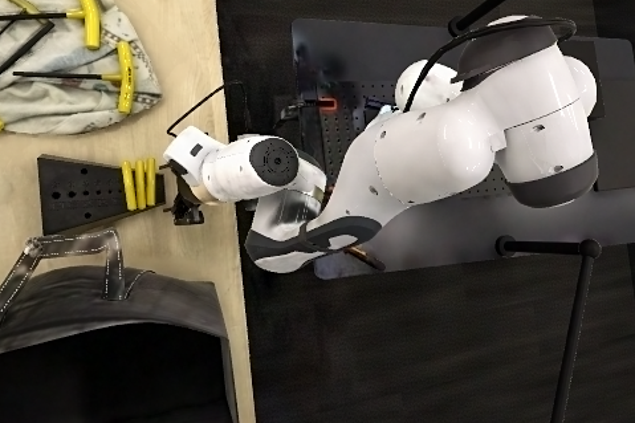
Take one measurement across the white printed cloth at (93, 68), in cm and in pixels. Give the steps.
Physical size ~ 26.2 cm
Edges: (16, 131), (136, 35)
Size in the image = sqrt((136 - 16)**2 + (131 - 35)**2) = 154 px
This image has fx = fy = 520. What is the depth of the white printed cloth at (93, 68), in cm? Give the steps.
Depth = focal length * physical size / size in the image = 520 * 26.2 / 154 = 88.5 cm
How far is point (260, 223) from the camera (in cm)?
75.9
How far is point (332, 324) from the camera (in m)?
1.948
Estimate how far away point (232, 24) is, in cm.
192.2
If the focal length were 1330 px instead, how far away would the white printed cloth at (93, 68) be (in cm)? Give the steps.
Depth = focal length * physical size / size in the image = 1330 * 26.2 / 154 = 226.3 cm
